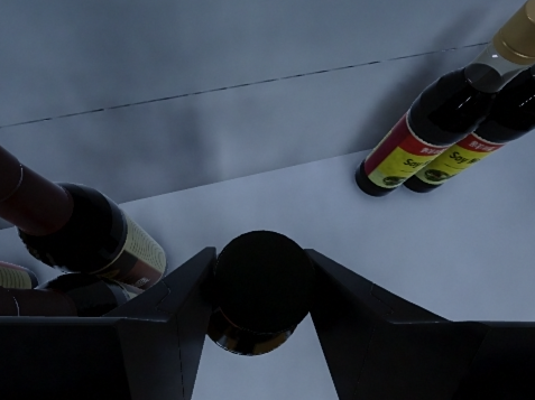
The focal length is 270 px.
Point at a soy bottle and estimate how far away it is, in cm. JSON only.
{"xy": [408, 139], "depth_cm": 28.8}
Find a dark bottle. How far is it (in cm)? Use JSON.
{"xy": [68, 217], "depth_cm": 17.4}
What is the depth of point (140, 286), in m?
0.301
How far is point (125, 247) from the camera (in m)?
0.221
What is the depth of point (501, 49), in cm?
19.8
